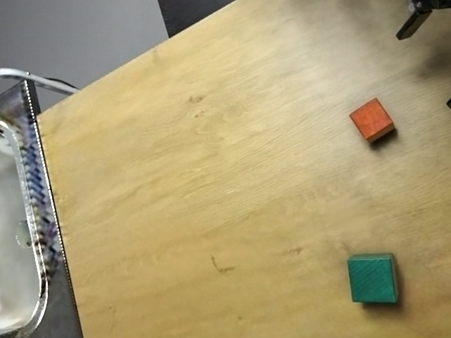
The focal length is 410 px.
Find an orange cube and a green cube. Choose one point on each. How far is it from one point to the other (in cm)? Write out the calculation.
Orange cube: pixel (373, 127), depth ≈ 50.3 cm
Green cube: pixel (364, 287), depth ≈ 48.2 cm
Difference in the image plane ≈ 19.1 cm
Depth difference = 50.3 - 48.2 = 2.1 cm
Total distance = √(difference in the image plane² + depth difference²) = √(19.1² + 2.1²) = 19.2 cm
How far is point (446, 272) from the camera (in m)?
0.494
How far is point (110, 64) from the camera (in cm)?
194.4
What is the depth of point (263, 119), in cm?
60.6
